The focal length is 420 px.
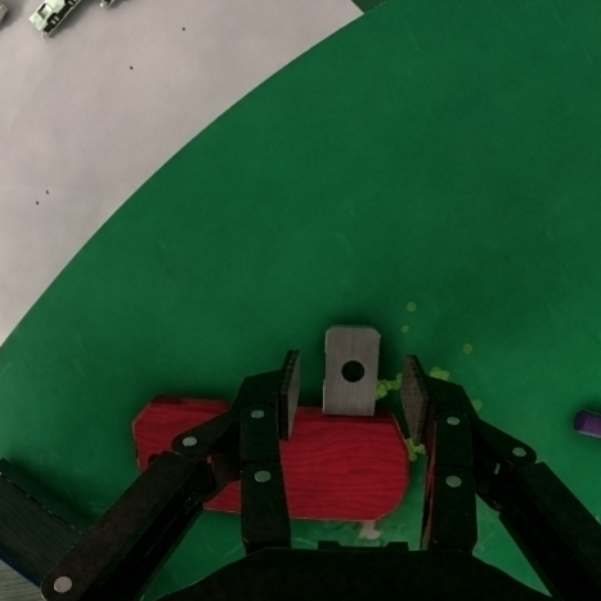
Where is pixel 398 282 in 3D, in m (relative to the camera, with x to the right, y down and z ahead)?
(0.042, -0.008, 0.173)

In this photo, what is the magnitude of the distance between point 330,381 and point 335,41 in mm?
150

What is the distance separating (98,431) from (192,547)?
84mm

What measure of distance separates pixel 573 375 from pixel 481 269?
0.074 m

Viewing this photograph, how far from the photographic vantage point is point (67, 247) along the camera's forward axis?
0.303m

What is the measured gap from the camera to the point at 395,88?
0.161 metres

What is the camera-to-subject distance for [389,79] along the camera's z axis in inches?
6.34

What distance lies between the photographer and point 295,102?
0.546 feet

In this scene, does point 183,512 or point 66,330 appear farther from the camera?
point 66,330

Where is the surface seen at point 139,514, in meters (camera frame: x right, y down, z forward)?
(-0.036, 0.046, 0.078)

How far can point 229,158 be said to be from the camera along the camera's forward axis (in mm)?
172

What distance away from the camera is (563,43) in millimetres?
149

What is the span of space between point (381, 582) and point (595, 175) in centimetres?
19.4

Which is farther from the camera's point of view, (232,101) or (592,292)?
(232,101)

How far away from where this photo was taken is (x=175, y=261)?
18.1 centimetres

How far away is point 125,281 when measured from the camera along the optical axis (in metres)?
0.184

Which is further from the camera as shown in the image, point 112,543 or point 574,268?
point 574,268
